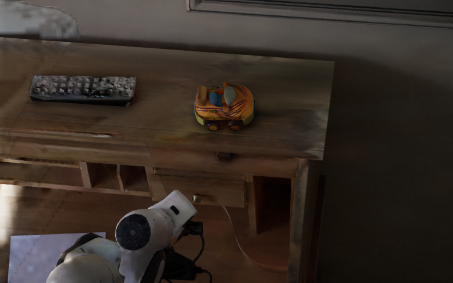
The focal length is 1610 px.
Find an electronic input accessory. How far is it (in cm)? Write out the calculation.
Location: (82, 85)
Opposite edges: (30, 89), (134, 91)
Size in the image = √((134 - 30)² + (91 - 89)²) = 104 px
Real size ≈ 21.9 cm
Depth = focal length · real size / size in the image = 1610 · 21.9 / 104 = 339.0 cm
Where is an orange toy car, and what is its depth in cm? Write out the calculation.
Location: (237, 103)
Opposite edges: (194, 107), (255, 105)
Size in the image = √((255 - 194)² + (107 - 105)²) = 61 px
Real size ≈ 12.4 cm
Depth = focal length · real size / size in the image = 1610 · 12.4 / 61 = 327.3 cm
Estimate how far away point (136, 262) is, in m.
3.088
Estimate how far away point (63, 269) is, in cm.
280.8
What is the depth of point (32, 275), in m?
3.595
